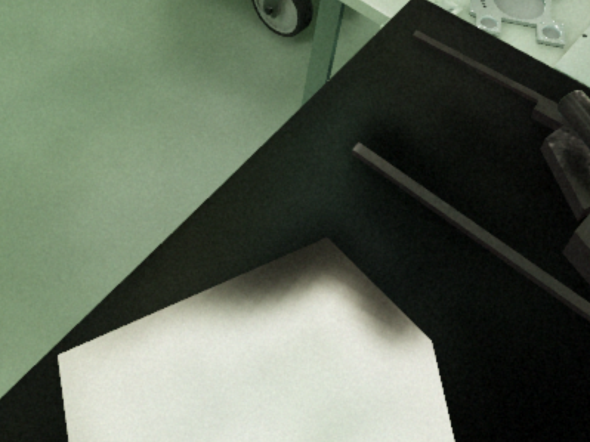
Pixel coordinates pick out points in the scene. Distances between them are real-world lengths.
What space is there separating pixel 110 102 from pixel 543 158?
1.441m

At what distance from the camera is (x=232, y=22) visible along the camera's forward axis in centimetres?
244.0

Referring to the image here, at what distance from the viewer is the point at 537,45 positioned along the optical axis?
1.495m

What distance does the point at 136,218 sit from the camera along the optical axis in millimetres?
2082

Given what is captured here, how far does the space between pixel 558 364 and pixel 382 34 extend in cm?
39.4

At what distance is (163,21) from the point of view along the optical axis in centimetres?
241.6

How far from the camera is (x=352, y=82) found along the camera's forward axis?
100.9 cm

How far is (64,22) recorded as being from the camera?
237.6 cm

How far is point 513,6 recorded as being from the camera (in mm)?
1534

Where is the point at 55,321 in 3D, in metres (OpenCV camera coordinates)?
(-0.451, 0.189, 1.926)

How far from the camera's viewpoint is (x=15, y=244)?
6.602 ft

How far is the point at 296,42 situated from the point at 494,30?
993 mm

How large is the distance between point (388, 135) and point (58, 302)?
3.742 feet

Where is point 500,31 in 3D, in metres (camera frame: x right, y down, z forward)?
(0.302, -0.278, 1.489)

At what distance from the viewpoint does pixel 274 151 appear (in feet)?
3.103

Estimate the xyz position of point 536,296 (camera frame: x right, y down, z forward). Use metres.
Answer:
(0.209, 0.065, 0.888)

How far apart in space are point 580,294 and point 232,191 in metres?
0.319

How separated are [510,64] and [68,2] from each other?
5.270 ft
